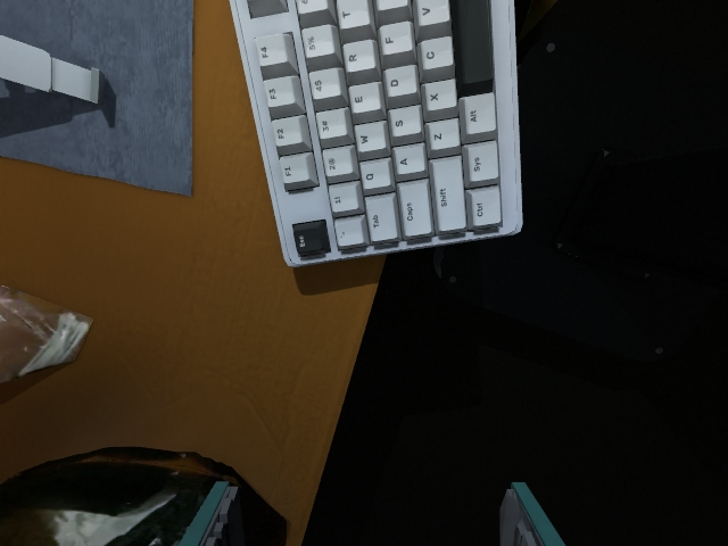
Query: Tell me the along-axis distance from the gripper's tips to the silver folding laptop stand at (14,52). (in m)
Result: 0.122 metres
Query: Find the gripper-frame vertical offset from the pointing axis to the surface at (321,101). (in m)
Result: up by 0.148 metres
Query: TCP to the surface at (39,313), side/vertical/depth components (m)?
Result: left by 0.263 metres, up by 0.010 metres, forward by 0.156 metres
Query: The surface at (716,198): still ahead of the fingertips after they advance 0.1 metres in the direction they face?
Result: yes
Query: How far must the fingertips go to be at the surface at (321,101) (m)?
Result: 0.181 metres
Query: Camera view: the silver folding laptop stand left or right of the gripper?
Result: left
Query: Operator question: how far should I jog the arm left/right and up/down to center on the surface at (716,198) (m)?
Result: right by 0.357 metres, up by 0.101 metres
